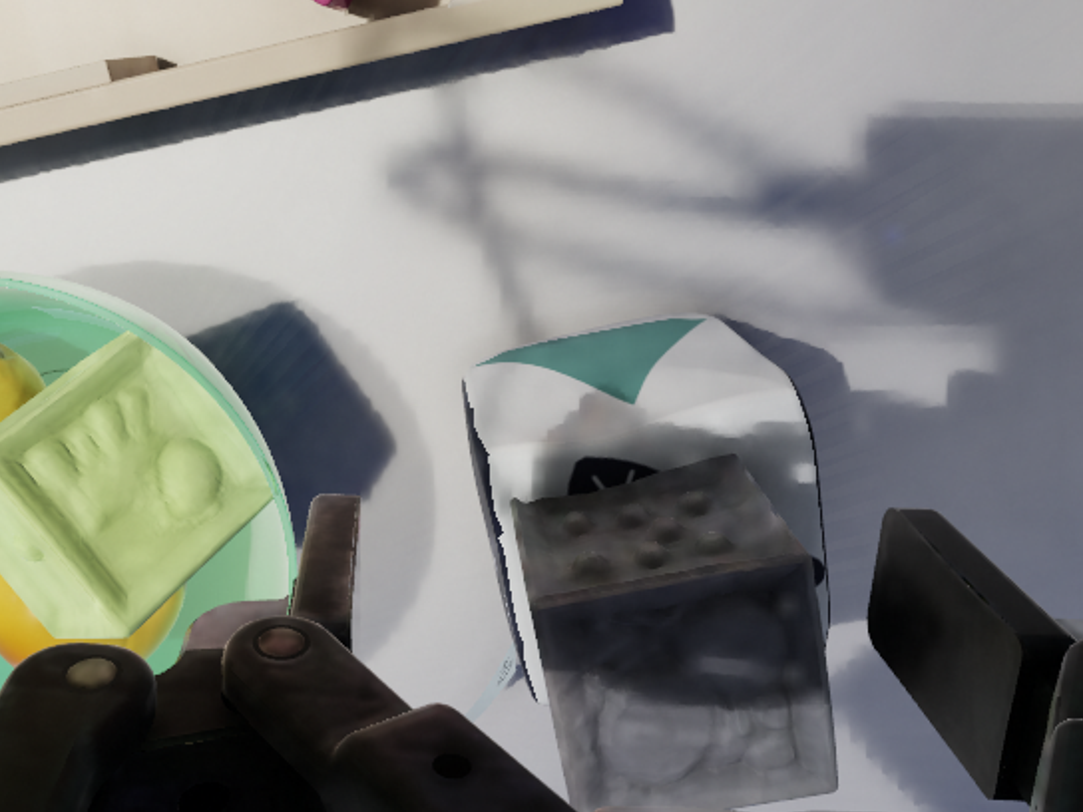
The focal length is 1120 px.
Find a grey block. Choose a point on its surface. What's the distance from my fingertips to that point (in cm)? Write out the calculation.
Where the fingertips would meet: pixel (608, 537), depth ≈ 17.0 cm
Grey block: pixel (642, 580), depth ≈ 21.3 cm
Ahead = object depth - fingertip depth = 21.3 - 17.0 = 4.3 cm
Right of the fingertips ≈ 1.5 cm
Down from the fingertips ≈ 1.6 cm
Total distance = √(ahead² + right² + down²) = √(4.3² + 1.5² + 1.6²) = 4.8 cm
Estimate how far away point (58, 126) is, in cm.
27.2
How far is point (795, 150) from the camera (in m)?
0.318
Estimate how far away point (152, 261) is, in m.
0.333
